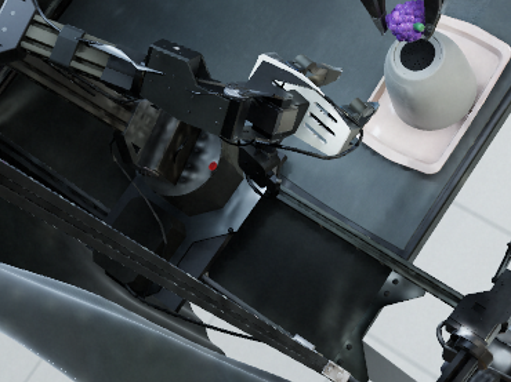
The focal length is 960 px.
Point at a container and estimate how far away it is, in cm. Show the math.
Position in the image: (430, 66)
Edges: (388, 92), (473, 71)
Span in the image = sqrt((473 - 388)**2 + (92 - 71)**2) = 88 px
Real span ~ 12.2 cm
Depth = focal length * real span / span in the image = 960 * 12.2 / 88 = 133.1 cm
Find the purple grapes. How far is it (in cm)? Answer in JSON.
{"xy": [403, 21], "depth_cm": 119.7}
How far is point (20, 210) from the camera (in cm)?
135.2
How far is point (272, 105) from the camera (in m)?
1.034
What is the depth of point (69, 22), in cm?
157.5
